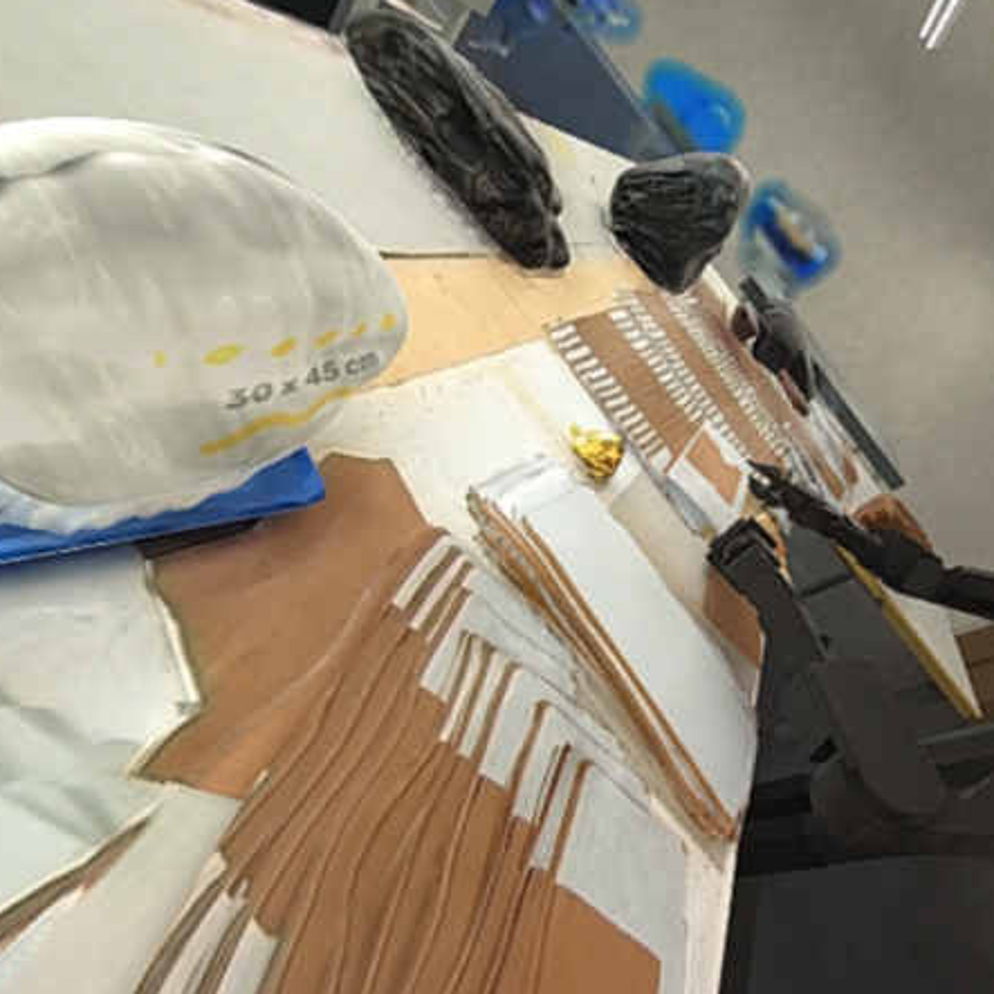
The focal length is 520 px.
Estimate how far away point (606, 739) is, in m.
0.554
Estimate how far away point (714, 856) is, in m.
0.579
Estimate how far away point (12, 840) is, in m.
0.257
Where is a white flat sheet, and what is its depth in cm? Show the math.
Location: (721, 508)
Endpoints: (682, 442), (742, 509)
Size in pixels = sqrt((742 - 682)^2 + (509 - 442)^2) = 90 px
True size ≈ 18.7 cm
Depth = focal length * true size / size in pixels = 520 * 18.7 / 90 = 108.0 cm
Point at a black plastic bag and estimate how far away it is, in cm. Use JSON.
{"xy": [431, 113], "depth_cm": 86.9}
